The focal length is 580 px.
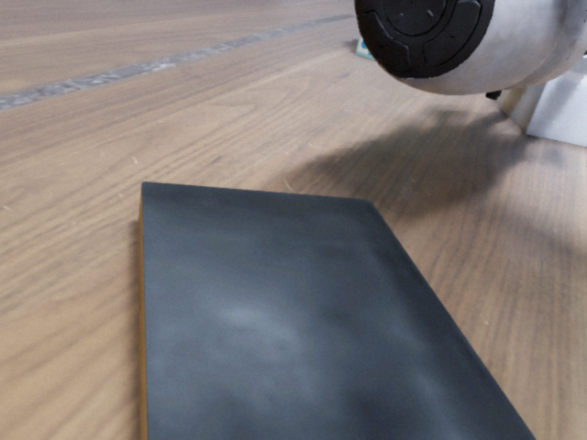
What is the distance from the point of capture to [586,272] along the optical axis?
325 mm

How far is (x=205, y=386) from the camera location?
0.538ft

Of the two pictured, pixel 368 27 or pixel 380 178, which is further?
pixel 380 178

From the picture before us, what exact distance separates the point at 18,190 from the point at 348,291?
0.548 ft

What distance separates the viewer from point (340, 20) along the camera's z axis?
890 mm

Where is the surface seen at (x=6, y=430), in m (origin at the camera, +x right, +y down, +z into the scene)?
(-0.082, 0.060, 0.164)

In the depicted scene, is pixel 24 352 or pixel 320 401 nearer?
pixel 320 401

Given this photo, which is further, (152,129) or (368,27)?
(152,129)

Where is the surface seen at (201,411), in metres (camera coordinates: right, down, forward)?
(-0.025, 0.052, 0.156)

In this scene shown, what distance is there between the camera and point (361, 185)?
1.195 feet

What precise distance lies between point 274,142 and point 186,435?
271mm

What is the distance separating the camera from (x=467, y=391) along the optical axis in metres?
0.185

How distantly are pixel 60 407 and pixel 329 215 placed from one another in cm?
14.3

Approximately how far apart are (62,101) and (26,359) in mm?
239

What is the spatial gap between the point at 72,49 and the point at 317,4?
0.600m

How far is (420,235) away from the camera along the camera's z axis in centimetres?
32.2

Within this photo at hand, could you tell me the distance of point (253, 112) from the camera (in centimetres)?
44.1

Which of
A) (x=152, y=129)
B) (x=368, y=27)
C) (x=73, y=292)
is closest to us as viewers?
(x=73, y=292)

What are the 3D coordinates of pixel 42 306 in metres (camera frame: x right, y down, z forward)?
(-0.092, 0.032, 0.210)

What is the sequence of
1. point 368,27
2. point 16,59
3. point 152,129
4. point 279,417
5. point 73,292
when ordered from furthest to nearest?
point 16,59 > point 152,129 > point 368,27 > point 73,292 > point 279,417

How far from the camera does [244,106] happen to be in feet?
1.467

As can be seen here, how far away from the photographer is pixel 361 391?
175 millimetres

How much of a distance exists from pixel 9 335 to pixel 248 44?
1.614ft
